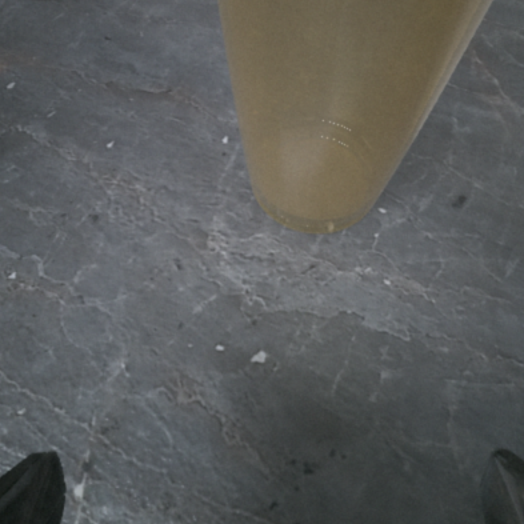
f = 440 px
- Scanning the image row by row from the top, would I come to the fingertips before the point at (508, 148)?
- no
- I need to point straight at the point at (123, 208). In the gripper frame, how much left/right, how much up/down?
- left 6.7 cm, up 1.1 cm
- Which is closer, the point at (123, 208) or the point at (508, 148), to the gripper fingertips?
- the point at (123, 208)
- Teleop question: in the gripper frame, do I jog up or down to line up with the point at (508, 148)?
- up
